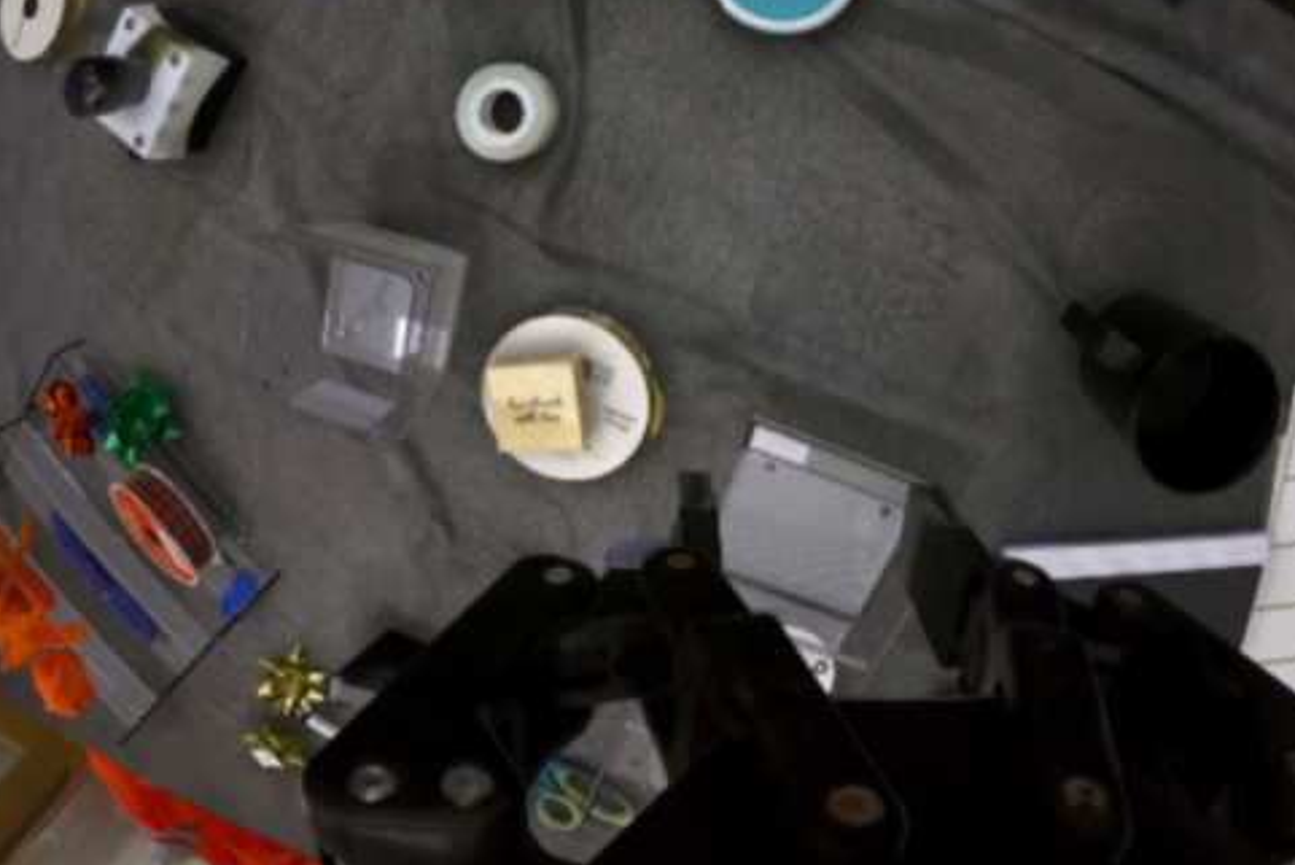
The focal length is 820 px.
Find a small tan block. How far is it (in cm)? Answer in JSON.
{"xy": [520, 408], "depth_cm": 44.1}
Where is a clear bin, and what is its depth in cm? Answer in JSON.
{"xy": [313, 335], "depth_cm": 45.4}
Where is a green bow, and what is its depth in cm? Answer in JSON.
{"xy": [144, 419], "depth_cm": 50.2}
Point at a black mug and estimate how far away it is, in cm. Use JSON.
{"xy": [1129, 357], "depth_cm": 33.1}
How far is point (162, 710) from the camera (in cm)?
70.5
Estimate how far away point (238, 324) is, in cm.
49.8
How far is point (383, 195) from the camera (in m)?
0.44
